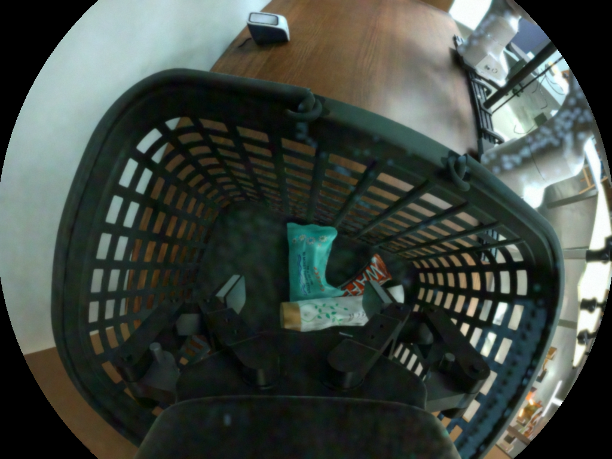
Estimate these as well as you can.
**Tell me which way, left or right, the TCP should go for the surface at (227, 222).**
left

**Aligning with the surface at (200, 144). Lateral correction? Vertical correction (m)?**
0.101 m left / 0.119 m up

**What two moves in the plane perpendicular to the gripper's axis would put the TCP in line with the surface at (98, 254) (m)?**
0.387 m left / 0.021 m down

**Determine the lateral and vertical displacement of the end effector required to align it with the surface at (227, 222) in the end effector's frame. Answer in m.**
0.132 m left / 0.023 m up

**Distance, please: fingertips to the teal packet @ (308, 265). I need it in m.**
0.134 m

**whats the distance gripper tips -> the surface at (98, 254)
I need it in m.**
0.403 m

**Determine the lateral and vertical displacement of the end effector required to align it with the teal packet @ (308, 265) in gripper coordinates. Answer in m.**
0.004 m right / 0.026 m down

